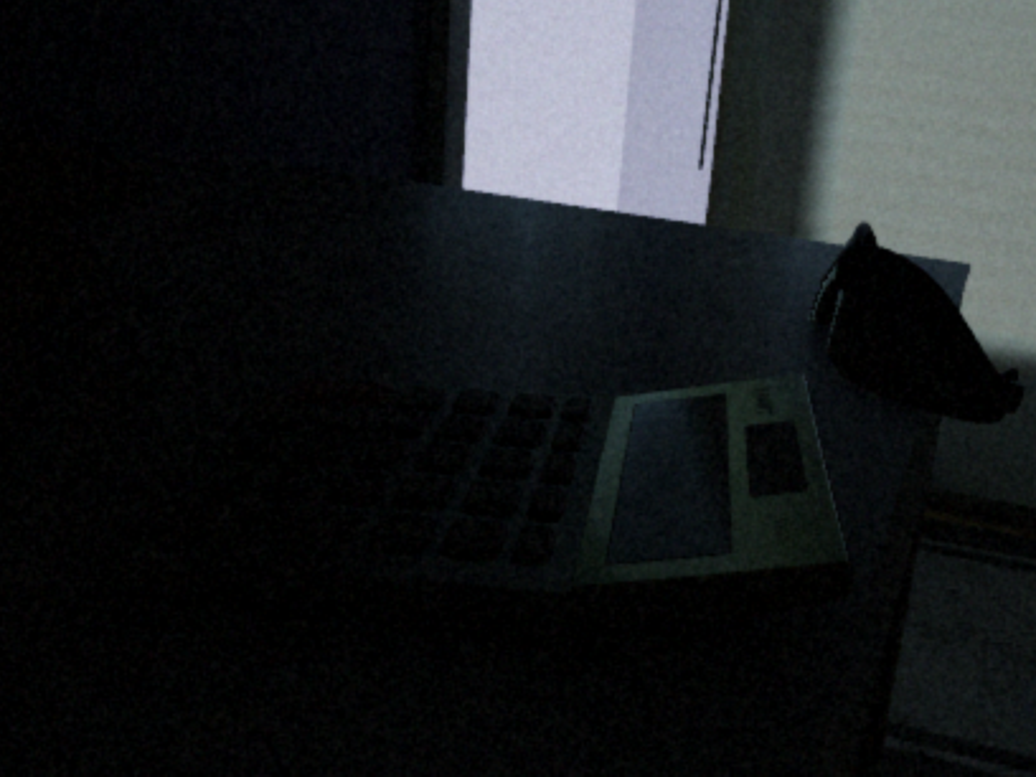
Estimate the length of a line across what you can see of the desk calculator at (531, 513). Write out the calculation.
True size ~ 13.9 cm
Edges: (129, 517), (840, 510)
Apparent size = sqrt((840 - 129)**2 + (517 - 510)**2) = 711 px
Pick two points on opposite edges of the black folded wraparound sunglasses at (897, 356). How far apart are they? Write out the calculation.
True size ~ 4.0 cm
Edges: (865, 389), (953, 302)
Apparent size = sqrt((953 - 865)**2 + (389 - 302)**2) = 124 px
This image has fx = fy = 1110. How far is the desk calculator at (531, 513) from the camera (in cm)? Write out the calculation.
Distance = focal length * true size / apparent size = 1110 * 13.9 / 711 = 21.7 cm
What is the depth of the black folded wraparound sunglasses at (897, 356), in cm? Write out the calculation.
Distance = focal length * true size / apparent size = 1110 * 4.0 / 124 = 35.8 cm
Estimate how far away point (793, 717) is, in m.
0.194
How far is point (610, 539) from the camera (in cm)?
21.3
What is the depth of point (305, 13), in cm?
79.5
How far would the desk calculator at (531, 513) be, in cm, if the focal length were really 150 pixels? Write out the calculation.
Distance = focal length * true size / apparent size = 150 * 13.9 / 711 = 2.9 cm
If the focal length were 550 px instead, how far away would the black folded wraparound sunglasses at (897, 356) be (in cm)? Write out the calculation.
Distance = focal length * true size / apparent size = 550 * 4.0 / 124 = 17.7 cm
